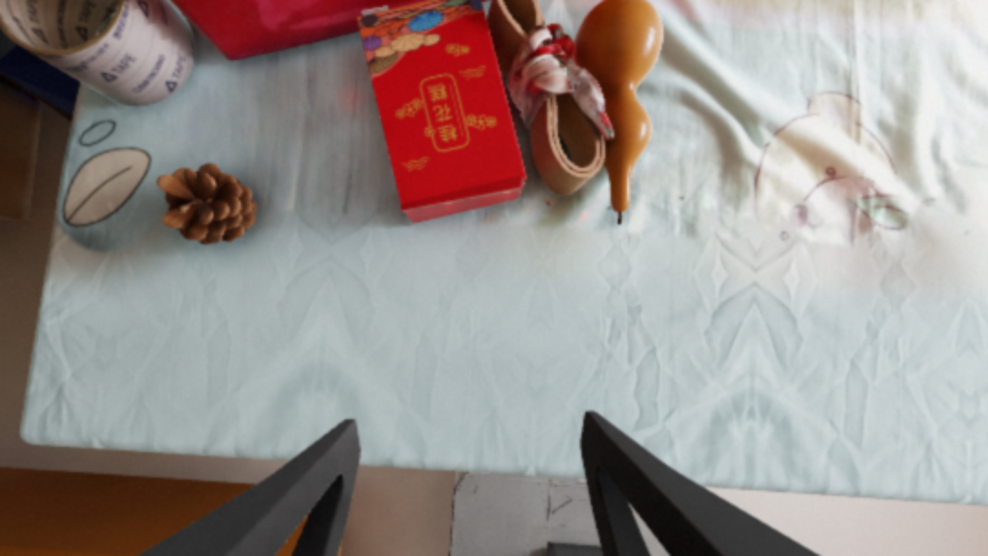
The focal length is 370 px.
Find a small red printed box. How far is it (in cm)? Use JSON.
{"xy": [445, 108], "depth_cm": 21.9}
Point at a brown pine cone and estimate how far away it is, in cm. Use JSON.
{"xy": [212, 205], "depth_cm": 23.0}
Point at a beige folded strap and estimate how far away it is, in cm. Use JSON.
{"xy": [555, 92], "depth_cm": 21.4}
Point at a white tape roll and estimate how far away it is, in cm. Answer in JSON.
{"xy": [128, 57], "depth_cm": 22.5}
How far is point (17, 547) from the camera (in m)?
0.67
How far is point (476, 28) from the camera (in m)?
0.22
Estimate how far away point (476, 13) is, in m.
0.22
